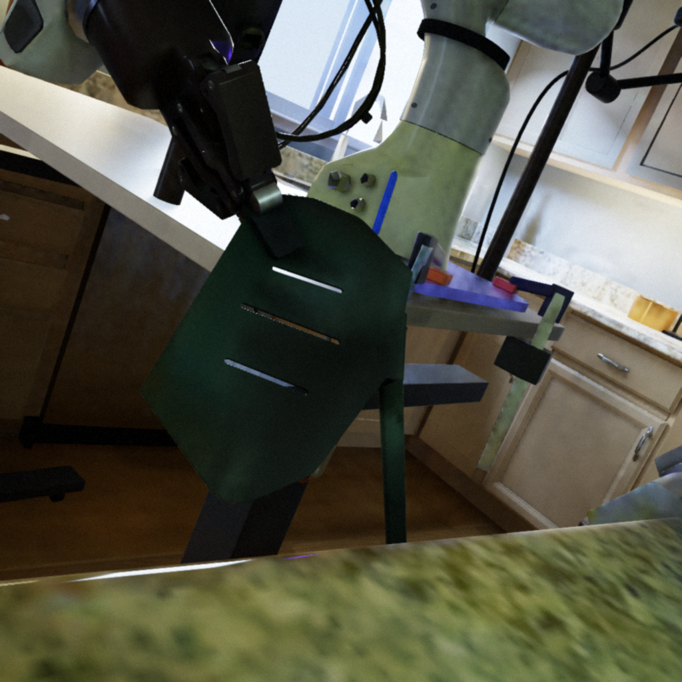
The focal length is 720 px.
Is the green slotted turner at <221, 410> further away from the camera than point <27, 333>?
nope

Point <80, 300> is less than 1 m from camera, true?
nope

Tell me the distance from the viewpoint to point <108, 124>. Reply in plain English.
That's 1.134 m.

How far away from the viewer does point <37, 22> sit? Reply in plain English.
Around 0.421 m.

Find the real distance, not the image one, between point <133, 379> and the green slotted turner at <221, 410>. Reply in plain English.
About 1.732 m apart.

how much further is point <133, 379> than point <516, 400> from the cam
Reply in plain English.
That's about 1.093 m.

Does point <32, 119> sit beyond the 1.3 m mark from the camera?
nope

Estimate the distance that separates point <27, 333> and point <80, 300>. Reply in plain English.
Around 0.151 m.

